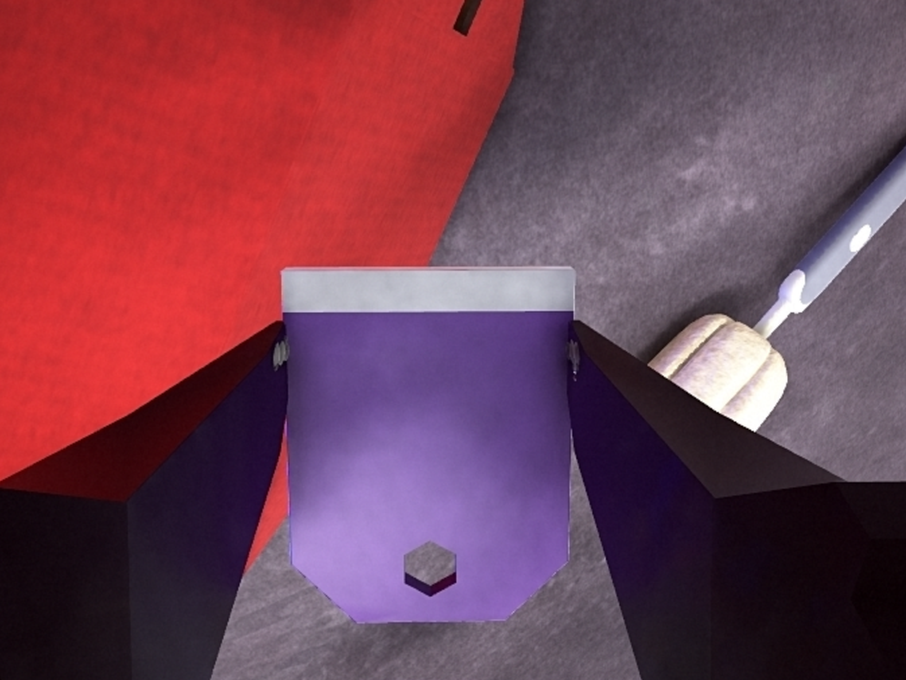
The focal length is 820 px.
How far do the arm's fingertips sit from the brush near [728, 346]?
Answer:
That's about 9.8 in.
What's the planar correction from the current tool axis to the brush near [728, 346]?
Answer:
Go 5.0 in right and 4.4 in down.
